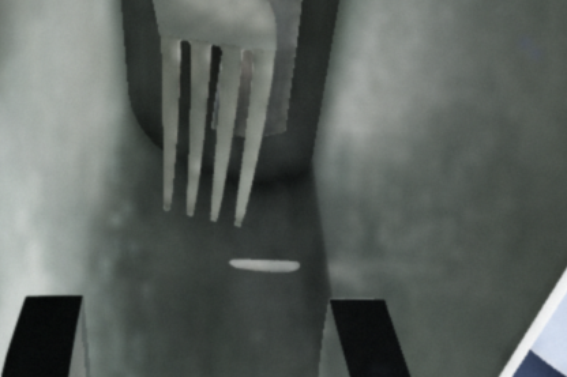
Tell me how to nudge the arm so it's aiming right at the fork at (x=225, y=4).

0.8 centimeters to the right; 1.2 centimeters up

How much should the hand move in the plane perpendicular to the gripper's axis to point right at point (x=295, y=40)?
1. 2.4 centimeters to the left; 0.1 centimeters up 2. 2.4 centimeters to the right; 0.1 centimeters up

2

How far are you from point (x=130, y=165)? Measure from the fingertips.
1. 10.5 centimeters 2. 20.2 centimeters 3. 38.8 centimeters

1

What's the straight-line gap from fingertip to point (x=121, y=241)?
1. 1.6 centimeters 2. 9.0 centimeters 3. 2.8 centimeters 4. 5.0 centimeters

2

How far ahead of the fingertips, along the approach axis, is the fork at (x=225, y=4)?
1. 8.5 centimeters 2. 15.6 centimeters 3. 4.6 centimeters

1

How far is point (x=295, y=40) beyond where the jaws currently end, along the gripper axis?
1. 9.1 centimeters 2. 4.7 centimeters

1

